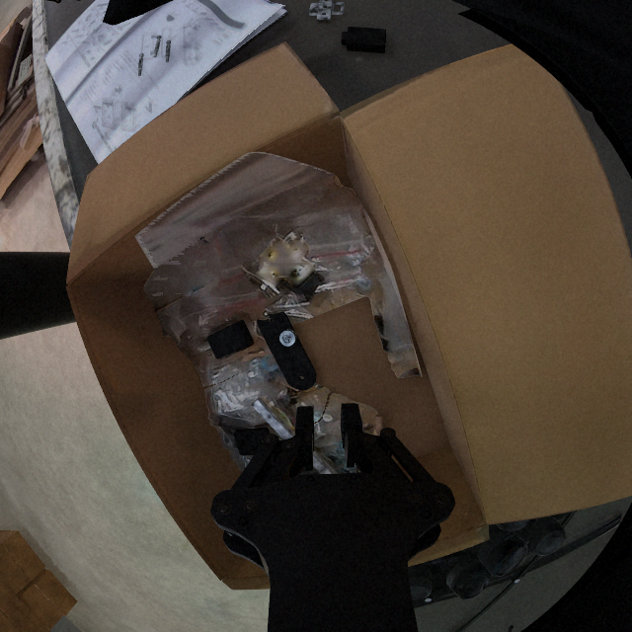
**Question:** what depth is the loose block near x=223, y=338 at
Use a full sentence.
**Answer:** The camera depth at the loose block near x=223, y=338 is 29.7 centimetres.

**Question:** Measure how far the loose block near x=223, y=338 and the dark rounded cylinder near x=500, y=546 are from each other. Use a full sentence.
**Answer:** The direct distance between the loose block near x=223, y=338 and the dark rounded cylinder near x=500, y=546 works out to 39.9 centimetres.

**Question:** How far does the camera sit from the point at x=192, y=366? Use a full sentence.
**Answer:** Along the camera's viewing axis, the point at x=192, y=366 is 33.7 centimetres out.

